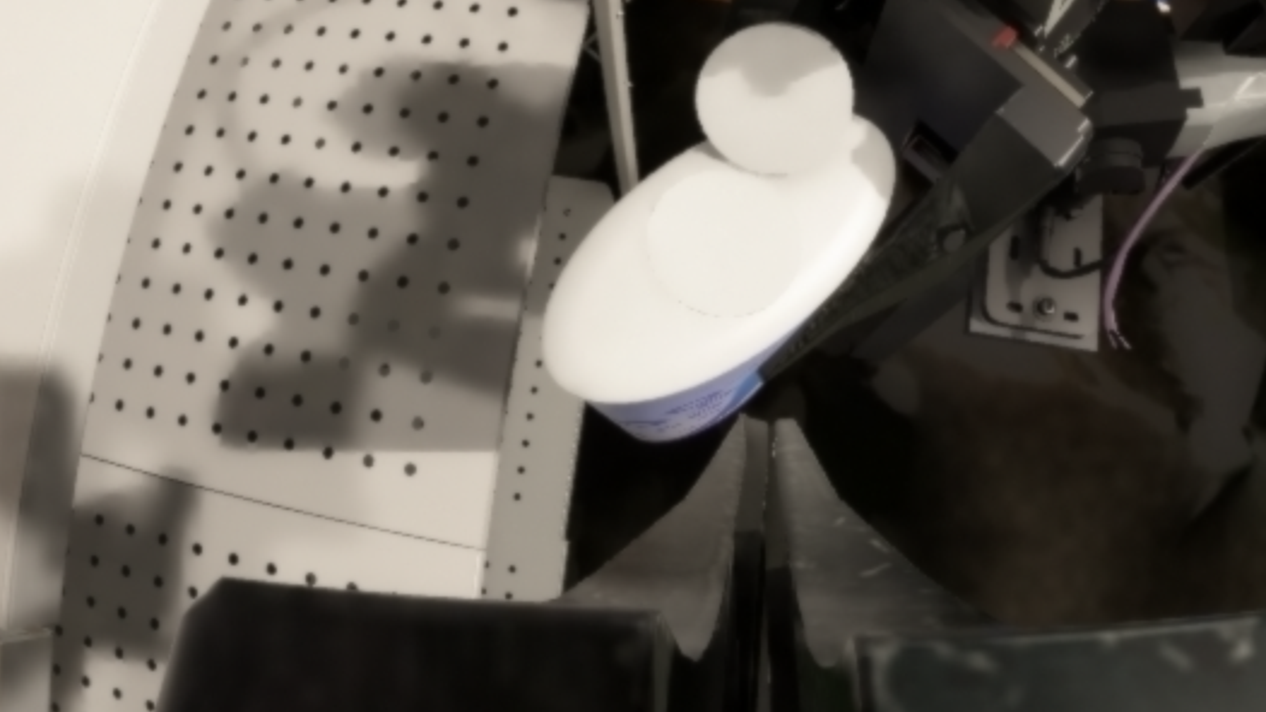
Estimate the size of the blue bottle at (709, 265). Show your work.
True size ≈ 10.7 cm
Edges: (606, 415), (847, 67)
Size in the image = √((847 − 606)² + (415 − 67)²) = 423 px
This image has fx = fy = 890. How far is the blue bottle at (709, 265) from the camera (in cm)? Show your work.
Distance = focal length × true size ÷ size in the image = 890 × 10.7 ÷ 423 = 22.5 cm
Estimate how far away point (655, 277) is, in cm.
21.6
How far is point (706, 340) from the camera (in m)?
0.214
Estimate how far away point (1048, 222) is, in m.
0.486
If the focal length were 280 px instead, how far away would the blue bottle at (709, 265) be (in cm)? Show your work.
Distance = focal length × true size ÷ size in the image = 280 × 10.7 ÷ 423 = 7.1 cm
